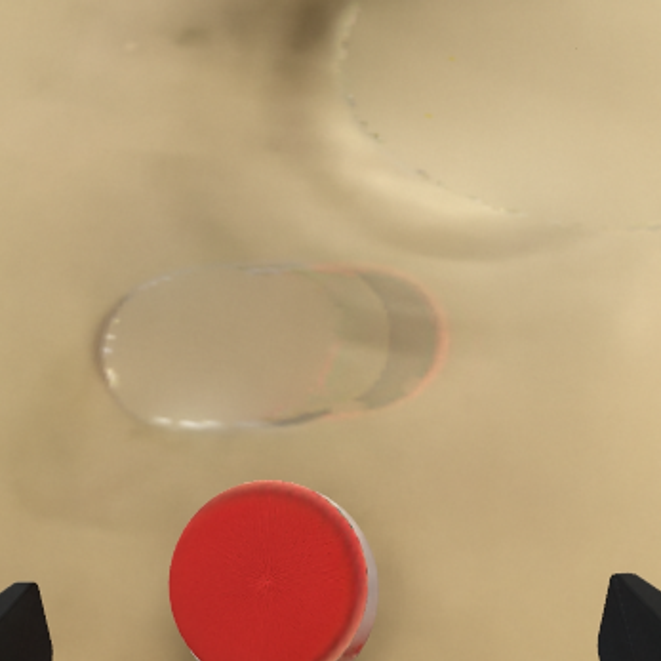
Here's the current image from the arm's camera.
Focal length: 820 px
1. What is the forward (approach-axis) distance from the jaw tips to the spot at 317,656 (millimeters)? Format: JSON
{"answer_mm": 26}
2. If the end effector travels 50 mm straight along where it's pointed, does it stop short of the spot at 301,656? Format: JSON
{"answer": false}
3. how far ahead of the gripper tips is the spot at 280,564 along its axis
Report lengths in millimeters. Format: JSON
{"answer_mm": 39}
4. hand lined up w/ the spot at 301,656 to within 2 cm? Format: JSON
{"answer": false}
